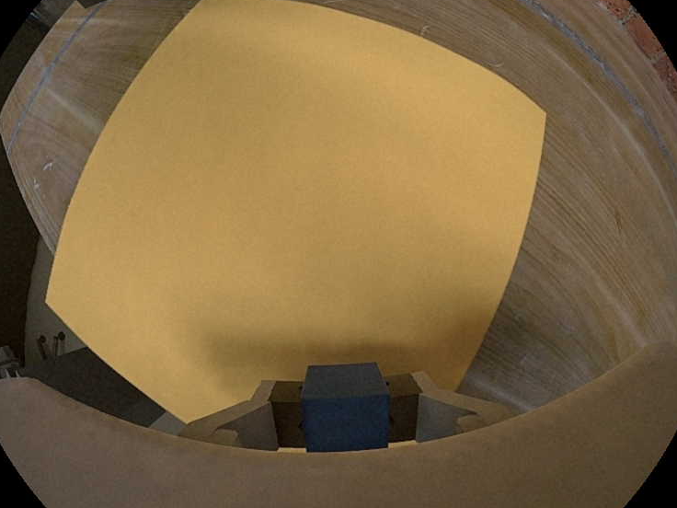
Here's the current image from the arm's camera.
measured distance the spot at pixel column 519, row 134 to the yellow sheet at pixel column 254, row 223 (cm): 17.3
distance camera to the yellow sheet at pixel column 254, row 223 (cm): 13.3
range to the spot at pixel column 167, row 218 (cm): 13.3
